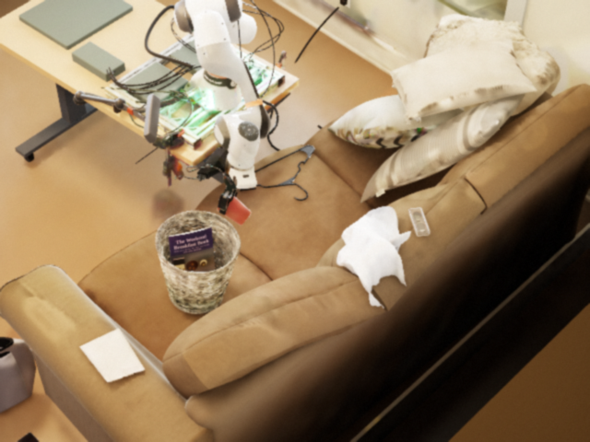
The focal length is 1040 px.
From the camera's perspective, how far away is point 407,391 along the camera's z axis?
12.158 ft

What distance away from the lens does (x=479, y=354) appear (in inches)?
159.04

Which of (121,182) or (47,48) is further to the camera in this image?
(121,182)

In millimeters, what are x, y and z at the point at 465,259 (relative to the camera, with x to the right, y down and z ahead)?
(586, 132, 3585)

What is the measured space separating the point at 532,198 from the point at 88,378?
66.03 inches

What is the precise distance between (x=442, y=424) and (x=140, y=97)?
164.6 cm

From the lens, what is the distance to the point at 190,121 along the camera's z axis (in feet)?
12.456

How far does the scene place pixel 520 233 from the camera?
3.824 m

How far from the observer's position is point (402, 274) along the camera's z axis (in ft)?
10.523

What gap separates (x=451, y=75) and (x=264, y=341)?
133.9 cm

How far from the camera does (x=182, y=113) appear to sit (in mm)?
3878

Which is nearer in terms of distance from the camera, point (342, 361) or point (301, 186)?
point (342, 361)

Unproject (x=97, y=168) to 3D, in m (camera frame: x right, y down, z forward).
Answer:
(-0.895, -0.236, 4.711)

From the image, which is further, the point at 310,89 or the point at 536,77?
the point at 310,89

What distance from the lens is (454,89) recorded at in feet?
12.158

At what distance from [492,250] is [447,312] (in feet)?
0.912

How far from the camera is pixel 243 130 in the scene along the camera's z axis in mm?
3140
